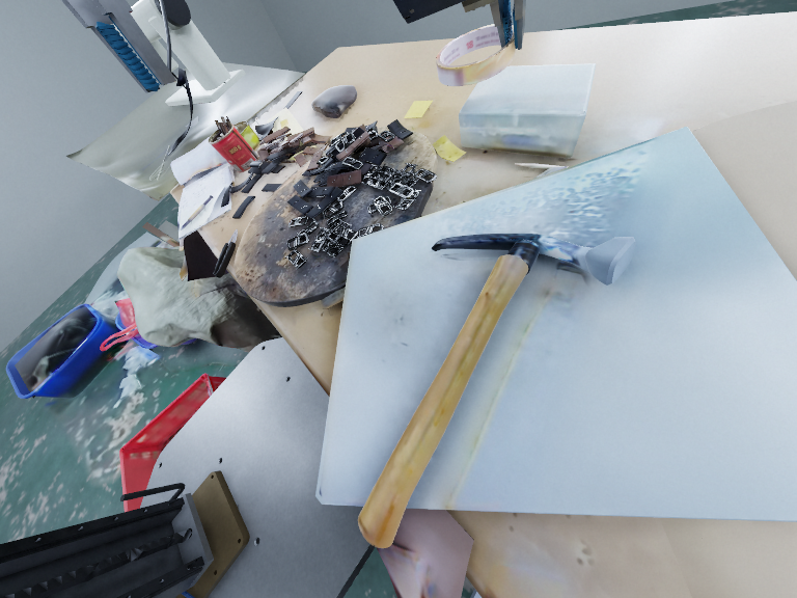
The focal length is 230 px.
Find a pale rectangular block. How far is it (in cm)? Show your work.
Pixel: (514, 113)
Edge pixels: (467, 99), (586, 111)
Span in pixels = sqrt((586 - 467)^2 + (111 - 99)^2) = 120 px
Real span ≈ 14.8 cm
Distance from the camera = focal length * real span / span in pixels = 230 * 14.8 / 120 = 28.4 cm
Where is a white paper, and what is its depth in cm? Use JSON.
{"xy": [198, 182], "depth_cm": 56.8}
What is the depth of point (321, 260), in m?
0.314
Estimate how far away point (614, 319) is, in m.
0.152
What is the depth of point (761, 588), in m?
0.122
